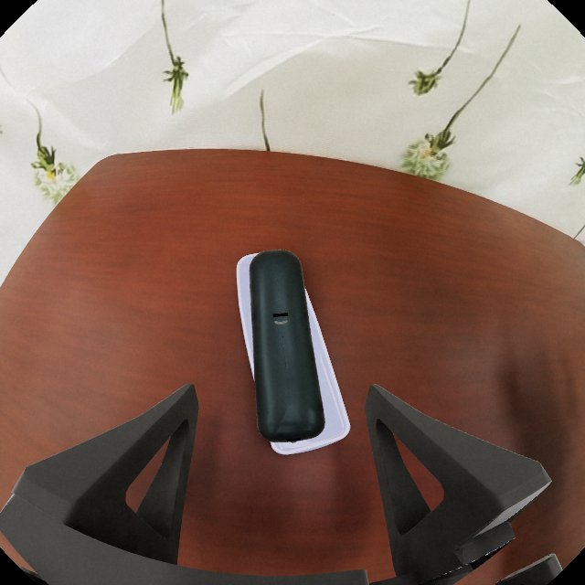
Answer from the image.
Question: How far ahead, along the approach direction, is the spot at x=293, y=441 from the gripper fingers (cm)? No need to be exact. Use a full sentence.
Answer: Along where the gripper points, the separation between its tips and the spot at x=293, y=441 is 2 centimeters.

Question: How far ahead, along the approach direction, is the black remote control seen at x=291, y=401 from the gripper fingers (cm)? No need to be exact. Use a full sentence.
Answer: Along where the gripper points, the separation between its tips and the black remote control seen at x=291, y=401 is 3 centimeters.

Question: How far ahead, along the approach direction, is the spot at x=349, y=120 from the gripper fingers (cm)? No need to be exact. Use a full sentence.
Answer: Along where the gripper points, the separation between its tips and the spot at x=349, y=120 is 25 centimeters.

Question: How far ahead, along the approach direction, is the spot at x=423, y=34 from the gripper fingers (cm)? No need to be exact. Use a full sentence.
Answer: Along where the gripper points, the separation between its tips and the spot at x=423, y=34 is 14 centimeters.

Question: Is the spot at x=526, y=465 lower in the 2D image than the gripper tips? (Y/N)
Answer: Y.

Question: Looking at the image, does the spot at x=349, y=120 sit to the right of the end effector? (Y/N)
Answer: Y.

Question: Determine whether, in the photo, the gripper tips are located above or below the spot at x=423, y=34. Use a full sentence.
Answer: The gripper tips appear below the spot at x=423, y=34 in the photo.

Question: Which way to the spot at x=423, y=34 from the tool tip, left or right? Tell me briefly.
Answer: Measured against the claw, the spot at x=423, y=34 lies right.

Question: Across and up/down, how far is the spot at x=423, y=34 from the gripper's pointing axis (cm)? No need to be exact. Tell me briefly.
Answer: You'd move 13 centimeters right and 25 centimeters up.

